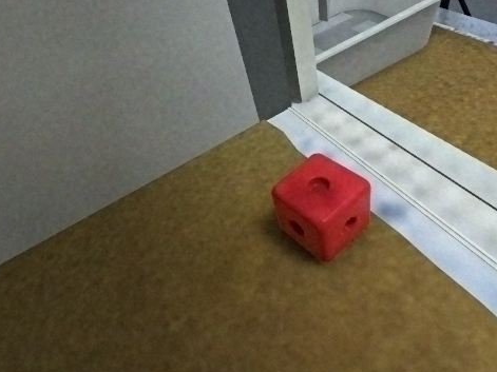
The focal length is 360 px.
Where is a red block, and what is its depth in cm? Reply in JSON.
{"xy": [307, 203], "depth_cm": 15.9}
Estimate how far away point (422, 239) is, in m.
0.171
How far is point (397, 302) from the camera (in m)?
0.153
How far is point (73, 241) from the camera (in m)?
0.227
